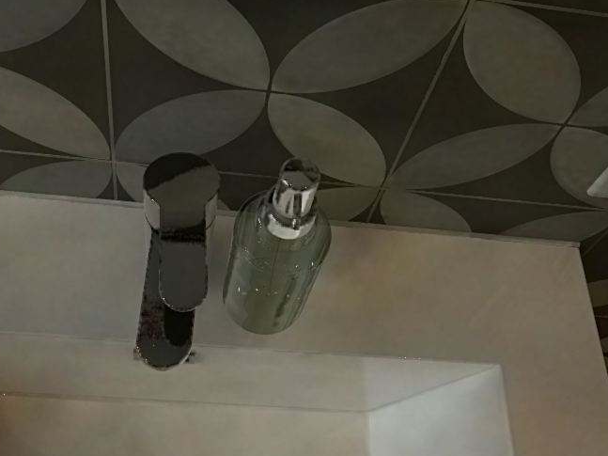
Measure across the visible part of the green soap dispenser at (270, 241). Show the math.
Actual size: about 6.8 cm
Edge pixels: (233, 225), (322, 264)
Size in the image = sqrt((322 - 233)^2 + (264 - 225)^2) = 97 px
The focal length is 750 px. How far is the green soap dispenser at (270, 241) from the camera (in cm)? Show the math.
Depth = focal length * actual size / size in the image = 750 * 6.8 / 97 = 52.6 cm
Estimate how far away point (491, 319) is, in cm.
65.1
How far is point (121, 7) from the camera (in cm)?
46.4
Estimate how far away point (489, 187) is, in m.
0.632
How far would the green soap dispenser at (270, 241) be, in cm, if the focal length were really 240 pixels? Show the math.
Depth = focal length * actual size / size in the image = 240 * 6.8 / 97 = 16.8 cm
